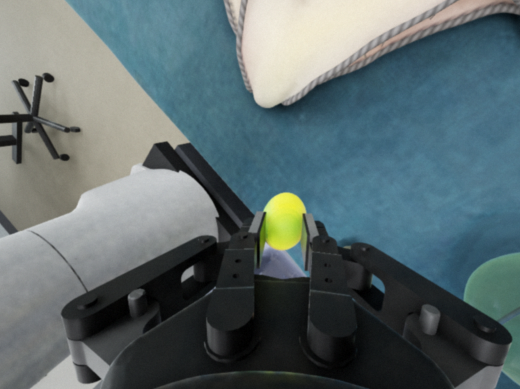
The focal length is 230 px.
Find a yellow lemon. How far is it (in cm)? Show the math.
Location: (289, 221)
Opposite edges: (283, 193), (287, 249)
Apparent span = sqrt((287 - 283)^2 + (249 - 193)^2) = 56 px
Actual span ≈ 3.9 cm
Distance = focal length * actual span / apparent span = 230 * 3.9 / 56 = 16.0 cm
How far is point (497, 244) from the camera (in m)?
0.184
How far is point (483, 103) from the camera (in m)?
0.160
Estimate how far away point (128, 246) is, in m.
0.205
